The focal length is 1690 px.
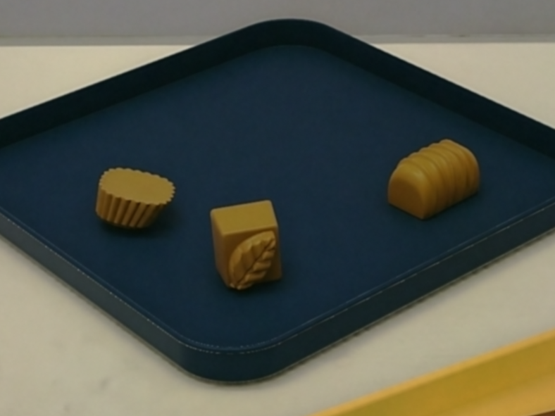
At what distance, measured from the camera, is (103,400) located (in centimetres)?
52.1

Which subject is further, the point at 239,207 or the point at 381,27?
the point at 381,27

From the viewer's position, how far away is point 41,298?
571 mm

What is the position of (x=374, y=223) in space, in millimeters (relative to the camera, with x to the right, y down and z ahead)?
(35, 6, 603)

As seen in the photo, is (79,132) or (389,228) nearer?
(389,228)

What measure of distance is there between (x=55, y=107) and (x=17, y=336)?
0.464 ft

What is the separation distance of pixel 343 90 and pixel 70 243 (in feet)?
0.500

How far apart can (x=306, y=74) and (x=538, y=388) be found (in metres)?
0.232

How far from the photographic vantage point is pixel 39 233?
1.980 feet

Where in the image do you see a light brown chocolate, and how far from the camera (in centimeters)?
[136,202], 59.0 centimeters

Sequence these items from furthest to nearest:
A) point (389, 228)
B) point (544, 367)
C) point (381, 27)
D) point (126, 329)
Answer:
point (381, 27) > point (389, 228) > point (126, 329) > point (544, 367)

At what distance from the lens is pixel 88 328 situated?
55.5 centimetres

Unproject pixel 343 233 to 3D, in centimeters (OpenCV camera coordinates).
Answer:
(2.3, 0.9, 59.8)

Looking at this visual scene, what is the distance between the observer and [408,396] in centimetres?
49.7

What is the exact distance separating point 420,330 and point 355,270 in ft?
0.128

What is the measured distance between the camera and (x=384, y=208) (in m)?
0.611

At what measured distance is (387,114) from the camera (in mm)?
674

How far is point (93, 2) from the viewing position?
787mm
